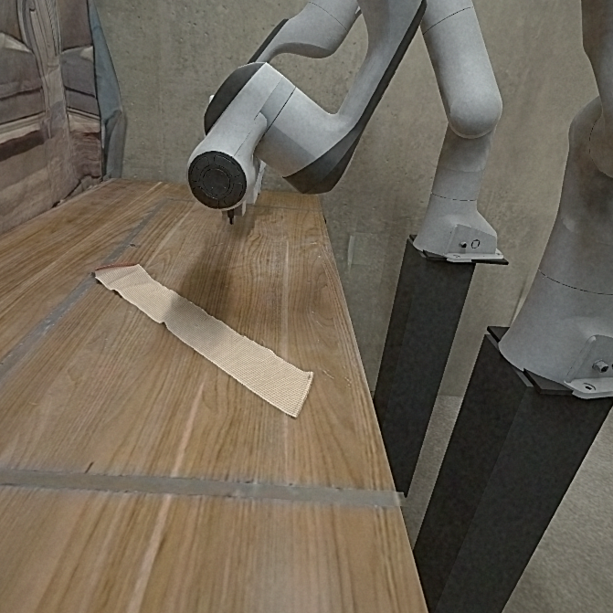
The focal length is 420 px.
I want the one farther from the camera, the spot at (x=540, y=163) or the beige cloth strip located at (x=176, y=313).

The spot at (x=540, y=163).

I want the one farther from the camera, the spot at (x=65, y=170) or the spot at (x=217, y=84).

The spot at (x=217, y=84).

I want the one farther from the camera, the spot at (x=33, y=161) or the spot at (x=406, y=427).

The spot at (x=406, y=427).

Where along the depth axis is the spot at (x=421, y=135), counting from the camera? (Unit: m)

1.45 m.

How far into the scene is the spot at (x=196, y=37), counting from the camera? (Unit: m)

1.30 m.

